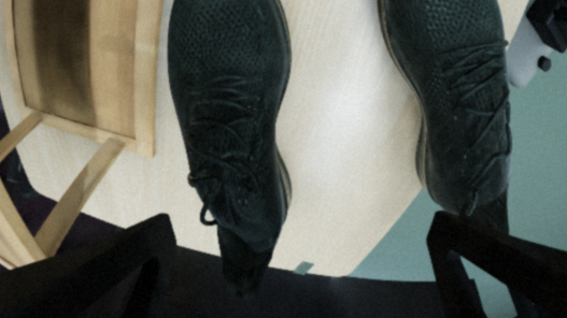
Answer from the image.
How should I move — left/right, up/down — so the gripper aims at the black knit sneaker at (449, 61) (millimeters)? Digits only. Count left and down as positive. -99, -48
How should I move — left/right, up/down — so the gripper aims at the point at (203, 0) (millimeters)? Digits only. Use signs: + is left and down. 58, -82
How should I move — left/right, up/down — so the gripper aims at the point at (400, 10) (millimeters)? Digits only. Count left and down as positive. -69, -79
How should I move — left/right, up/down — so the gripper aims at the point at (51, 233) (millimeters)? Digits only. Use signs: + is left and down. 200, 71
